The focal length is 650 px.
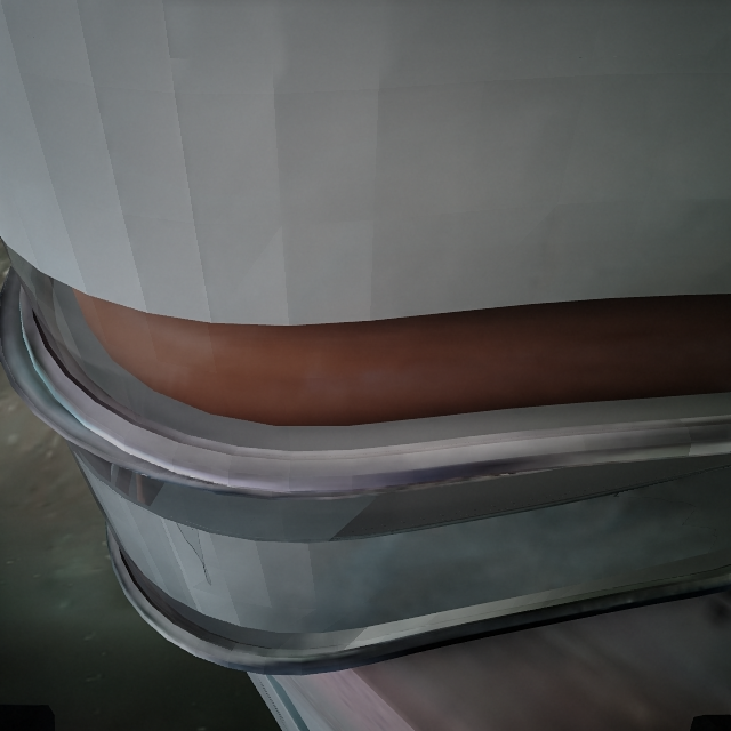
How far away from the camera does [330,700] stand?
0.478ft

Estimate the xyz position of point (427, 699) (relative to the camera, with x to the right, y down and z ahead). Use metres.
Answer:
(0.011, 0.060, 0.117)

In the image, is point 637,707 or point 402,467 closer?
point 402,467

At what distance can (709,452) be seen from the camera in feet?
0.25

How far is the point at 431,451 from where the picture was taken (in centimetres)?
7.1

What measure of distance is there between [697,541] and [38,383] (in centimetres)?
10.9

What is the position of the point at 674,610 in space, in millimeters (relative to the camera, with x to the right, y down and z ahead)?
(61, 48, 128)

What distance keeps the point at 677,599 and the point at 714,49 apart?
0.11m

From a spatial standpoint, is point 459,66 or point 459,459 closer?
point 459,66

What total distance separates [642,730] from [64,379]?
0.361ft

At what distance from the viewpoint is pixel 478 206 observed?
50 millimetres

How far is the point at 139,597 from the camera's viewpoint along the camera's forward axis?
125 mm

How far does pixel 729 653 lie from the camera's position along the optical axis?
12.2 cm

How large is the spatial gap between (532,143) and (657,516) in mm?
75

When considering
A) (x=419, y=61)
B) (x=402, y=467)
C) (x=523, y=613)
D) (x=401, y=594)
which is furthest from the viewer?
(x=523, y=613)

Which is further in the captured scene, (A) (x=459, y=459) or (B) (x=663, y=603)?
(B) (x=663, y=603)

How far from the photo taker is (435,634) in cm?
12.2

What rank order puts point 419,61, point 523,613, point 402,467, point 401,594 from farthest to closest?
1. point 523,613
2. point 401,594
3. point 402,467
4. point 419,61

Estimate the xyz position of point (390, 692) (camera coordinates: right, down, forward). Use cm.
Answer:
(0.4, 5.9, 11.7)

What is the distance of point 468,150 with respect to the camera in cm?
4.7

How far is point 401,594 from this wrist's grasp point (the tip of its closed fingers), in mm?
25

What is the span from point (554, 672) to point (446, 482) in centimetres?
6.7

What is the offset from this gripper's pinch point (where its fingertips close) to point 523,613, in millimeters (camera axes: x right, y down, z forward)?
(29, -2, 42)

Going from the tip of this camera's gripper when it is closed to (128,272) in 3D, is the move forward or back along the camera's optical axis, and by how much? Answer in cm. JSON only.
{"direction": "back", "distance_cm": 2.5}

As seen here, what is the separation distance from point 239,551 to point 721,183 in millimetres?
71

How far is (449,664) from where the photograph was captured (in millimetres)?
121

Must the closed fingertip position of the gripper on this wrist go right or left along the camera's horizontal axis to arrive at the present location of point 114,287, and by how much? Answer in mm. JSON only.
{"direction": "left", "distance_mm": 23}
